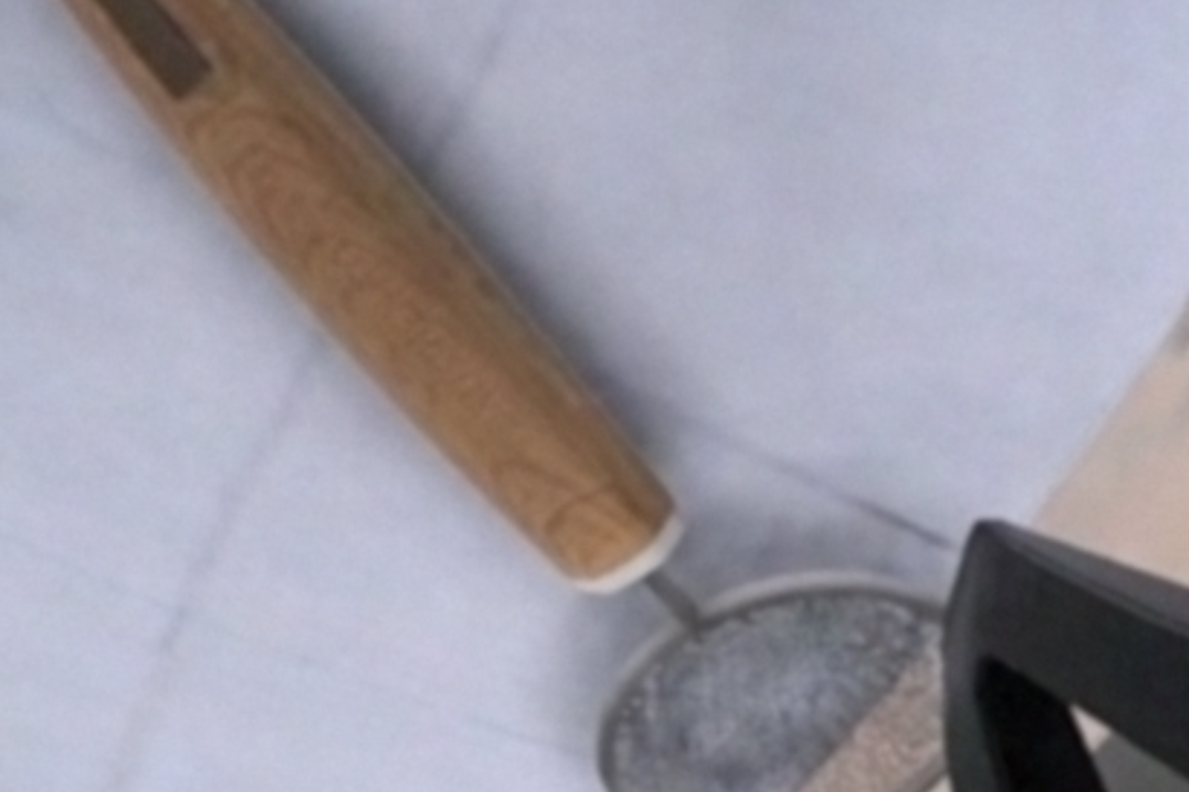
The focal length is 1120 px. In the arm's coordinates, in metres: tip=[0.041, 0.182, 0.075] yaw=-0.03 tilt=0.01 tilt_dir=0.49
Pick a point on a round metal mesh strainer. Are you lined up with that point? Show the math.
Round metal mesh strainer: pixel (535, 459)
Spot straight below the gripper: (406, 315)
Error right in the image: about 0.018 m
Error up in the image: about -0.021 m
Image right, in the arm's axes = (cos(yaw), sin(yaw)) = (cos(-0.03), sin(-0.03)) = (1.000, -0.030)
Image up, in the arm's axes = (-sin(yaw), cos(yaw)) = (0.030, 1.000)
Move = error right * image right + error up * image up = 0.018 * (1.000, -0.030) + (-0.021) * (0.030, 1.000) = (0.017, -0.022) m
Goal = tip + move = (0.041, 0.182) + (0.017, -0.022) = (0.058, 0.160) m
Length of the move = sqrt(0.017^2 + (-0.022)^2) = 0.028 m
Lined up (within 0.02 m)? 0.028 >= 0.02, so no
